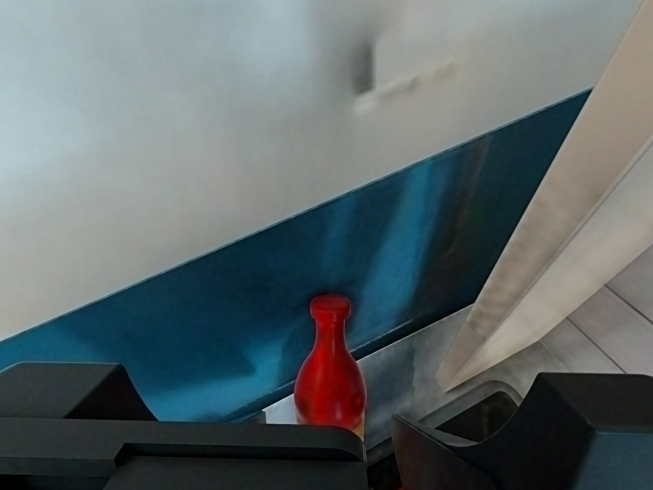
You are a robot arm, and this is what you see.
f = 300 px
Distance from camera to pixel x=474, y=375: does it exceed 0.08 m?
yes
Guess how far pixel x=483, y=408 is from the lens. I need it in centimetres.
Somewhere near 17.4 cm.
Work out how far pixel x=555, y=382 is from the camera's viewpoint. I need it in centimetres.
It's roughly 4.7 cm from the lens.
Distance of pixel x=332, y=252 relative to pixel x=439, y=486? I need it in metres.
Roughly 0.079 m in a straight line.
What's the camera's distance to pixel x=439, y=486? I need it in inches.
3.4 in, roughly.
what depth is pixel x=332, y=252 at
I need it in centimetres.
11.7 cm from the camera.
